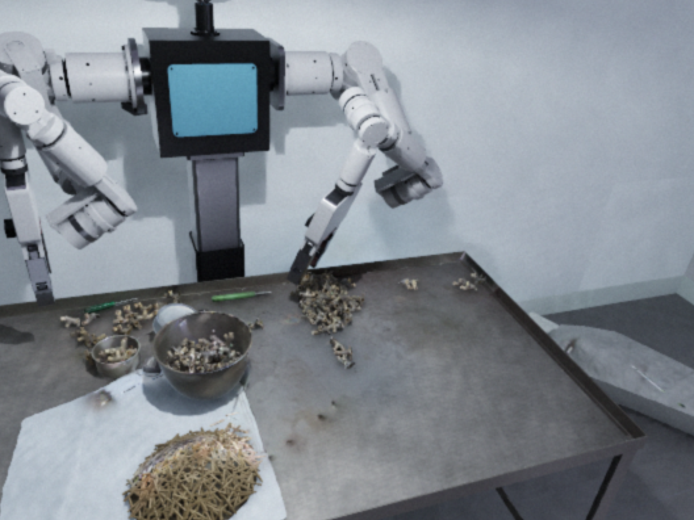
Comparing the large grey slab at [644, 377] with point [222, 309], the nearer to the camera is point [222, 309].
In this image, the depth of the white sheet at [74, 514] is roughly 3.1 feet.
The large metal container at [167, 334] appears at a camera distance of 4.0 feet.
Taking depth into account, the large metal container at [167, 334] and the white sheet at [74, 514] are 1.3 feet apart.
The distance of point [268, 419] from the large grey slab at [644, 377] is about 5.2 feet.
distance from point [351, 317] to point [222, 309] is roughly 1.1 feet
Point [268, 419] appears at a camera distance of 3.8 feet.
